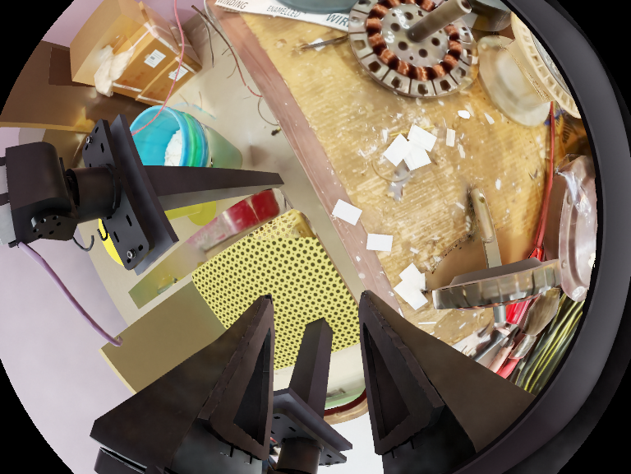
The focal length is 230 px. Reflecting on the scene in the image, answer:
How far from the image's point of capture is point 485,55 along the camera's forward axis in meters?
0.15

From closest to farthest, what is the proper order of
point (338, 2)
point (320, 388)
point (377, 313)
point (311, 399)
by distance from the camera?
point (377, 313), point (338, 2), point (311, 399), point (320, 388)

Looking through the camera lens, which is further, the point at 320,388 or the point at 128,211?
the point at 320,388

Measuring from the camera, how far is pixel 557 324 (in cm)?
18.9

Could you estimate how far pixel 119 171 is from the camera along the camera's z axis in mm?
197

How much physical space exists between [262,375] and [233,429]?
3.8cm

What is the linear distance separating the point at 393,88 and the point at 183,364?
9.38 inches

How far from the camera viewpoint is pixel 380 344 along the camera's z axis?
0.06 meters

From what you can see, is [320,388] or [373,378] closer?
[373,378]

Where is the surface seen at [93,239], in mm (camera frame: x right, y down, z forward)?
(-202, 2, 143)

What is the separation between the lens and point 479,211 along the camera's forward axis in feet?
0.61

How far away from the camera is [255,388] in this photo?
0.07 m

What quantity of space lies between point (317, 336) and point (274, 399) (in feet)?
0.85

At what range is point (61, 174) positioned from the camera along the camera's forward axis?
0.375 feet

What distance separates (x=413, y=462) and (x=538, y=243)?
29.1 cm

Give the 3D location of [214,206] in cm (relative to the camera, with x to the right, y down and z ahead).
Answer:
(-48.5, -14.5, 104.5)

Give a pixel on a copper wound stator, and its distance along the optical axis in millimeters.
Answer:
[426, 51], 152 millimeters

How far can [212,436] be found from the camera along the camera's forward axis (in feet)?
0.11
